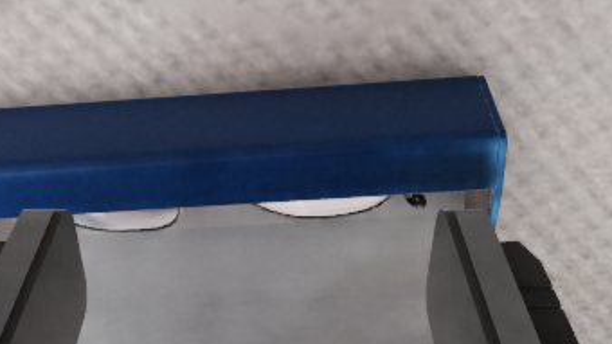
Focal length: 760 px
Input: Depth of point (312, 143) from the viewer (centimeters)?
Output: It's roughly 20.5 cm from the lens.
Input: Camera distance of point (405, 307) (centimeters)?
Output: 28.4 cm.
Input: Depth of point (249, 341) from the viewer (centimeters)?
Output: I'd say 29.5 cm.
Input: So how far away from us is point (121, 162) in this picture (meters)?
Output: 0.204 m from the camera.
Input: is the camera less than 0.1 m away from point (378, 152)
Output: nope
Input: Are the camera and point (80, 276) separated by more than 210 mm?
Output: nope
